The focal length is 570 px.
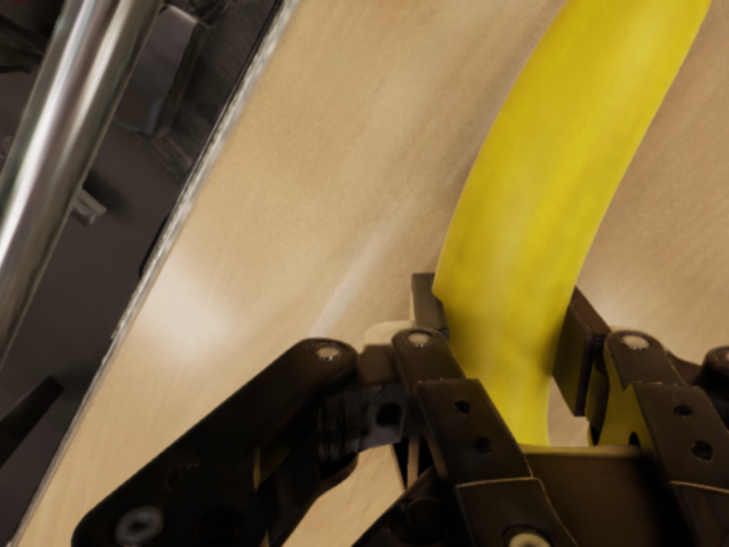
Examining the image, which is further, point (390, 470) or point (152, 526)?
point (390, 470)

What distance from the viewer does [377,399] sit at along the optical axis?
0.111m

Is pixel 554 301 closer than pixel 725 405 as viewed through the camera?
No

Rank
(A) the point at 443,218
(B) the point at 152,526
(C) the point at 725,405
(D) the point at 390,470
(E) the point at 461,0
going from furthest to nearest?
(D) the point at 390,470
(A) the point at 443,218
(E) the point at 461,0
(C) the point at 725,405
(B) the point at 152,526

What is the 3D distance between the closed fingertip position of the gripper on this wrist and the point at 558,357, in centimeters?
2.8

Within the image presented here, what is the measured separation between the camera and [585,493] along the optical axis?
3.15 inches

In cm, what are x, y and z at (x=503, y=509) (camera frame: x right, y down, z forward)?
(1.7, 2.9, 6.9)

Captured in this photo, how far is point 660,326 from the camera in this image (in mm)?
193

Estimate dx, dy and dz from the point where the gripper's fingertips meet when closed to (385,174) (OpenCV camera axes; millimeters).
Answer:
(-28, -40, 12)

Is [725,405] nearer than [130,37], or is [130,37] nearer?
[725,405]

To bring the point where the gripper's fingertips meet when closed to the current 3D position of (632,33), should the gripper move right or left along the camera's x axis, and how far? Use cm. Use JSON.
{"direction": "right", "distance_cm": 1.9}

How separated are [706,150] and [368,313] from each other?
4.63 inches

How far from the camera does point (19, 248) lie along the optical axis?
21.0cm

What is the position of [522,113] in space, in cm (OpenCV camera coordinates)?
(3.4, -3.4, 12.1)

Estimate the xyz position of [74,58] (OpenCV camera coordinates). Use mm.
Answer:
(-91, -67, 184)

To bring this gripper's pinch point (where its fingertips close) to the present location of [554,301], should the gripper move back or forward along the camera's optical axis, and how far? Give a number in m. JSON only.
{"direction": "back", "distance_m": 0.035}

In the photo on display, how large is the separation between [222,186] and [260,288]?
35 mm

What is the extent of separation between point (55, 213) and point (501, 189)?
164 mm

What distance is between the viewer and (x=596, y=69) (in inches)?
4.45

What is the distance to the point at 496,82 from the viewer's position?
165 millimetres

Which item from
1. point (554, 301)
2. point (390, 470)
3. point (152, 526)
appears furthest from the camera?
point (390, 470)

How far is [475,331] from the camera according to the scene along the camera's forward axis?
0.133m

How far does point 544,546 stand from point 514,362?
71mm

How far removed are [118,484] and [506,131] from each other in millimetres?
193

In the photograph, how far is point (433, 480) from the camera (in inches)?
3.26

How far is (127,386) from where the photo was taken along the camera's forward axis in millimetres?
206

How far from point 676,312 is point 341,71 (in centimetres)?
13.6
